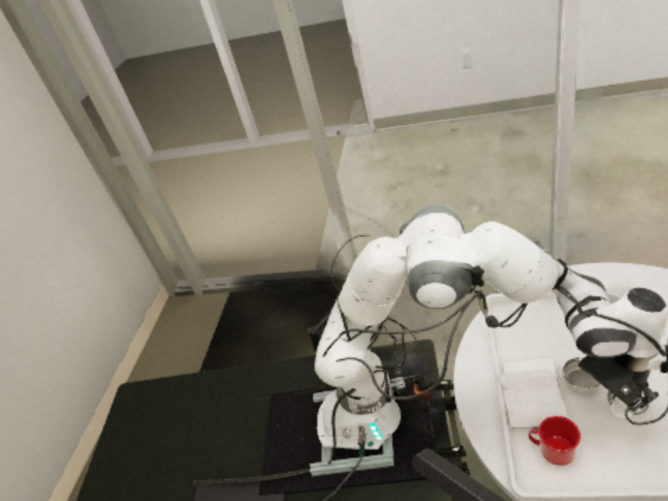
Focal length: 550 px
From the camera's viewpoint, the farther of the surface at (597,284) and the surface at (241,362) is the surface at (241,362).
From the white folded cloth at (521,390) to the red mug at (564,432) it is 0.15 m.
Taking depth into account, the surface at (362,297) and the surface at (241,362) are 1.85 m apart.
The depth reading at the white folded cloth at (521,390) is 1.43 m.
